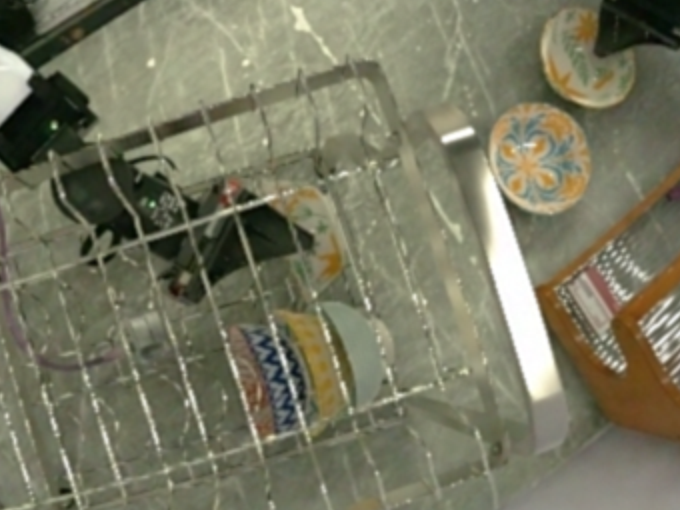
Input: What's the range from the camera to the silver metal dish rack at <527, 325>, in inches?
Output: 13.9in
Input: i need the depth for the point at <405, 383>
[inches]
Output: 29.9in
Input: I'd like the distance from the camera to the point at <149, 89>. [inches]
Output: 30.1in
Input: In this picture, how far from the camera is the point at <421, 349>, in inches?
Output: 30.1in
